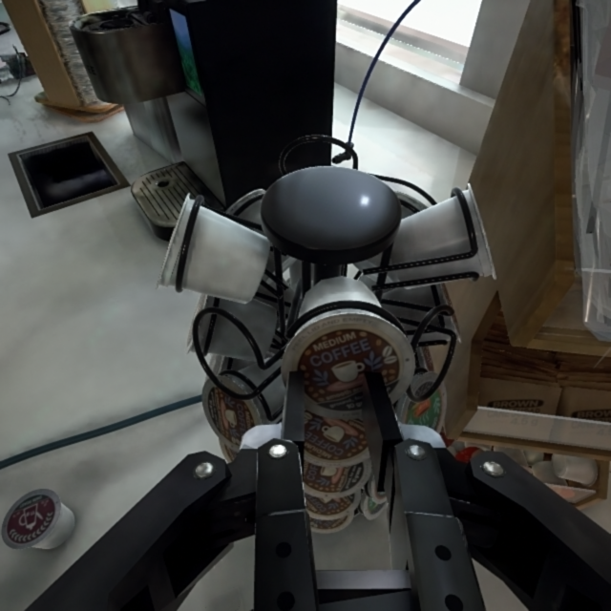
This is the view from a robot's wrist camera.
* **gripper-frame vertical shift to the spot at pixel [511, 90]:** 11.8 cm up.
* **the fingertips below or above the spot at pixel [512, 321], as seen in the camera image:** Below.
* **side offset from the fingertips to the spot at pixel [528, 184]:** 11.0 cm to the right.
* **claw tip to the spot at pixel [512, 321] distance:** 12.4 cm.
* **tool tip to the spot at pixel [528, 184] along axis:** 9.6 cm.
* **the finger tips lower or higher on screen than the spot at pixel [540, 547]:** Higher.
